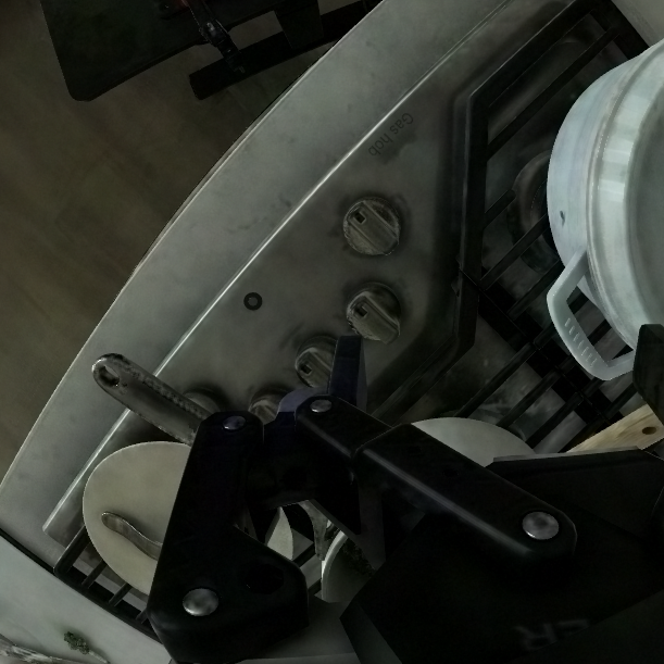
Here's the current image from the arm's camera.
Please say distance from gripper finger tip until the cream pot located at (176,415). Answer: 19.9 cm.
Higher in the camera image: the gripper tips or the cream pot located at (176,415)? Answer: The gripper tips.
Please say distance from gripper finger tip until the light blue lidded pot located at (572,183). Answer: 18.3 cm.
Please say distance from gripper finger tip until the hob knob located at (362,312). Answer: 23.1 cm.
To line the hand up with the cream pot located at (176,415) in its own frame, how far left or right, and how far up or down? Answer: 15.8 cm left, 8.7 cm down.
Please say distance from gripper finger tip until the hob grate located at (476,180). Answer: 23.7 cm.
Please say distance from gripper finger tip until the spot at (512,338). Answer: 28.2 cm.
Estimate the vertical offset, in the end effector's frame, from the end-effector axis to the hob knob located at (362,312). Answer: 7.8 cm down.
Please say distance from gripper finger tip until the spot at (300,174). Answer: 29.0 cm.
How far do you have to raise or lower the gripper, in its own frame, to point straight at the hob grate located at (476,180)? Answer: 1.5 cm up.
